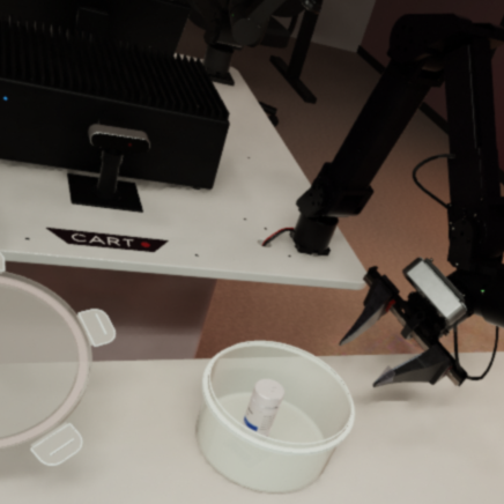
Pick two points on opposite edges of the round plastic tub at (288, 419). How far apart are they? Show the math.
True size ≈ 15.0 cm
Endpoints: (200, 407), (351, 428)
Apparent size = sqrt((351 - 200)^2 + (428 - 407)^2) = 152 px
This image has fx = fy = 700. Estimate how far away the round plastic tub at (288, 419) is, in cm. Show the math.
Distance from the camera = focal length * true size / apparent size = 700 * 15.0 / 152 = 69.1 cm
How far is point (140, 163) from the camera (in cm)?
107.9
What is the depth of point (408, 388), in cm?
90.9
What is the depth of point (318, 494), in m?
0.713
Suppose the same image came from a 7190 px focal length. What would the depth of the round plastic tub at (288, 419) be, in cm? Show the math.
Distance from the camera = focal length * true size / apparent size = 7190 * 15.0 / 152 = 709.5 cm
